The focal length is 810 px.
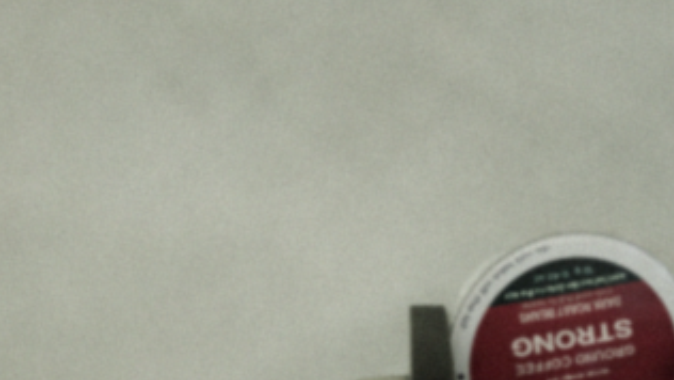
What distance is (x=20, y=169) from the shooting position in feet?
0.77

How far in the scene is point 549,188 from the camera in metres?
0.24

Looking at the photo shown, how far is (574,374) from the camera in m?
0.15

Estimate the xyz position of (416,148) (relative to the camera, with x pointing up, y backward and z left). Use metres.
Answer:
(0.012, -0.235, -0.023)

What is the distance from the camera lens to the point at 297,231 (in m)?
0.24

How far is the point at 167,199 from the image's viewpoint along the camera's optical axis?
0.24m

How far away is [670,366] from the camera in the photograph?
14.9cm

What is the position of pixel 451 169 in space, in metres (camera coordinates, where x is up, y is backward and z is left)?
(0.006, -0.236, -0.034)

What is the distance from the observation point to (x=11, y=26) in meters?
0.23

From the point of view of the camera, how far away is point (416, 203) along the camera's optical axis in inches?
9.34

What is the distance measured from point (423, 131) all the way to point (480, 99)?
1.9 centimetres

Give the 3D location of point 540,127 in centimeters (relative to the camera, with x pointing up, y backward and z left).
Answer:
(1.8, -23.4, -6.0)

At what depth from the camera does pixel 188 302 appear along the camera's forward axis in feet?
0.79

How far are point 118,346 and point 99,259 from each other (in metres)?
0.03

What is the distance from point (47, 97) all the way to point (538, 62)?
5.40 inches

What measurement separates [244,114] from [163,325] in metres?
0.07

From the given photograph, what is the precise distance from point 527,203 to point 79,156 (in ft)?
0.42

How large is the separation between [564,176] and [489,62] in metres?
0.04
